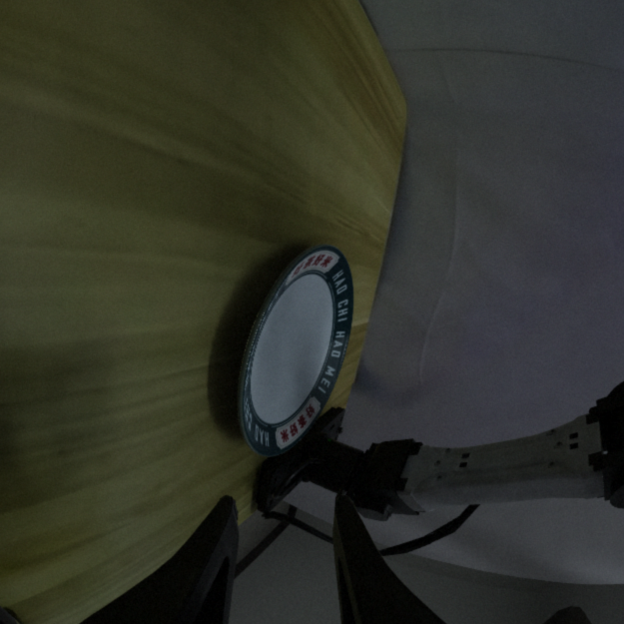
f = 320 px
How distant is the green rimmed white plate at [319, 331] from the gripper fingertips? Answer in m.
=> 0.235 metres
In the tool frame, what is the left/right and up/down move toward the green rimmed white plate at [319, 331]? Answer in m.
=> right: 0.018 metres, down: 0.043 metres
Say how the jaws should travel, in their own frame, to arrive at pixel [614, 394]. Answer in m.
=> right: 0.252 metres, down: 0.039 metres, forward: 0.070 metres
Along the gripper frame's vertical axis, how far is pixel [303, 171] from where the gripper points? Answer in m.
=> up: 0.110 metres
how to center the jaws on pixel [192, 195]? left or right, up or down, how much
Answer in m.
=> left: 0.054 metres, up: 0.093 metres
